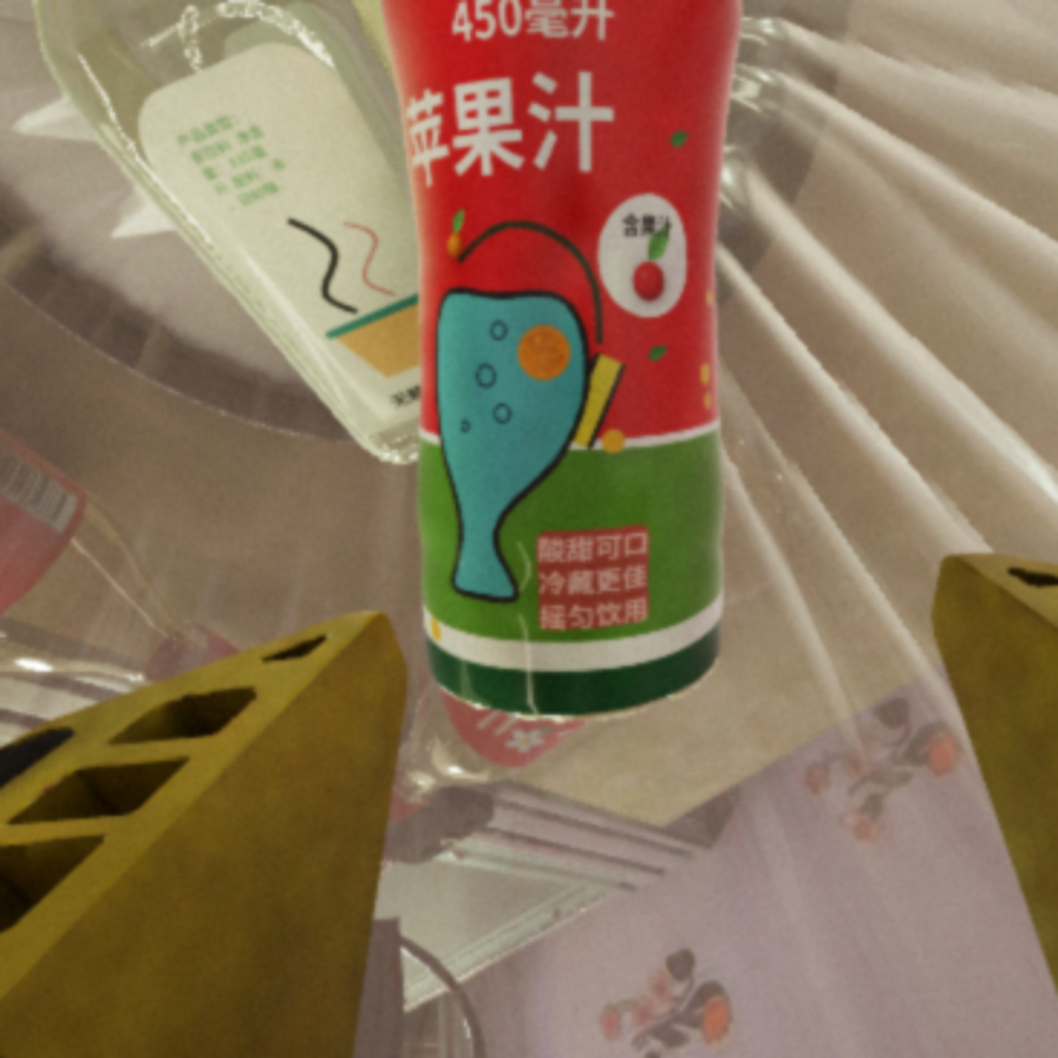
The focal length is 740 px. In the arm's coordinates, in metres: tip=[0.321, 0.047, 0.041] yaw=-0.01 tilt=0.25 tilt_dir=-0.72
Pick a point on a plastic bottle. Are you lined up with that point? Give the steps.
Plastic bottle: at (592, 358)
Where the gripper would land: (621, 483)
Error right in the image ~ 0.000 m
Error up in the image ~ 0.018 m
Image right, in the arm's axes = (cos(yaw), sin(yaw)) = (cos(-0.01), sin(-0.01)) = (1.000, -0.010)
Image up, in the arm's axes = (-sin(yaw), cos(yaw)) = (0.010, 1.000)
Move = error right * image right + error up * image up = 0.000 * (1.000, -0.010) + 0.018 * (0.010, 1.000) = (0.000, 0.018) m
New position = tip + move = (0.321, 0.047) + (0.000, 0.018) = (0.321, 0.065) m
Distance to move = sqrt(0.000**2 + 0.018**2) = 0.018 m
Lined up (within 0.02 m)? 0.018 < 0.02, so yes
